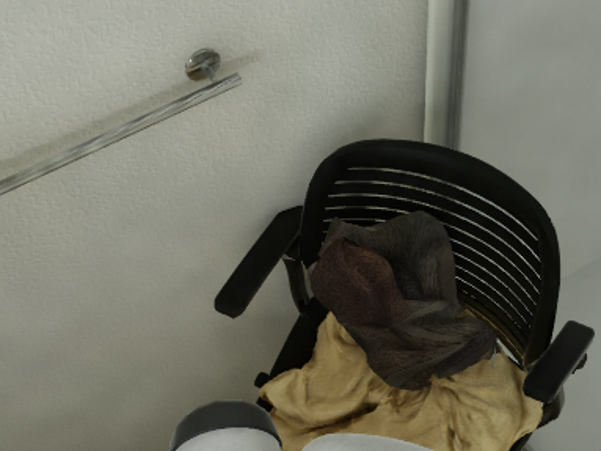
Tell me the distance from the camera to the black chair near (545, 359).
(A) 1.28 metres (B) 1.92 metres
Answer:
B
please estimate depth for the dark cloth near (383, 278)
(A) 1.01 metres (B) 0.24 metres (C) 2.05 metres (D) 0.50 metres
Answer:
C
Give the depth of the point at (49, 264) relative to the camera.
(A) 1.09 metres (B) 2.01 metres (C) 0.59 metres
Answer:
B
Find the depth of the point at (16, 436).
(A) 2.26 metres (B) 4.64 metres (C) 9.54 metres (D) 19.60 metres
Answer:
A
